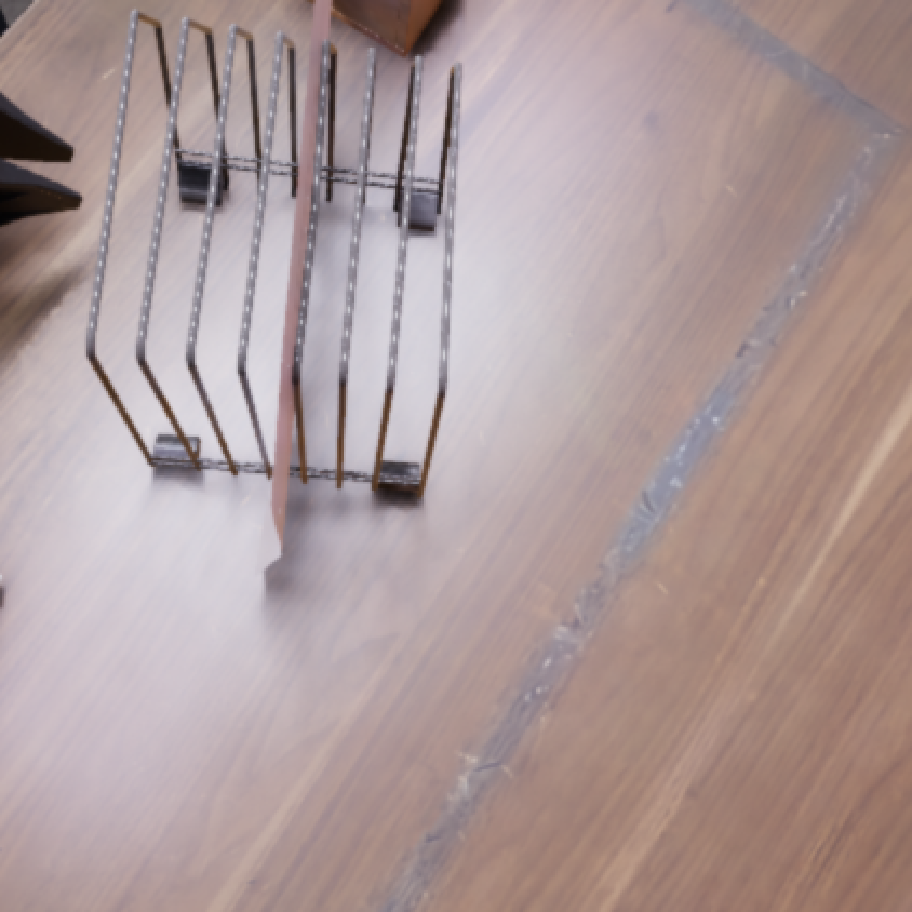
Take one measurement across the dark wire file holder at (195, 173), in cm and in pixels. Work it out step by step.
Real span ~ 22.0 cm
Edge pixels: (173, 466), (212, 34)
Apparent span = sqrt((212 - 173)**2 + (466 - 34)**2) = 434 px
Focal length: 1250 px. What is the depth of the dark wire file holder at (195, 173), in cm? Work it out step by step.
Depth = focal length * real span / apparent span = 1250 * 22.0 / 434 = 63.4 cm
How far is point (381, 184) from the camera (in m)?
0.71
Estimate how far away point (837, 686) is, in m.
0.71
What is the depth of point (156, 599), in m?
0.67
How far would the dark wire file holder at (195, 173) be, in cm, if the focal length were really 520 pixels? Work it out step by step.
Depth = focal length * real span / apparent span = 520 * 22.0 / 434 = 26.4 cm
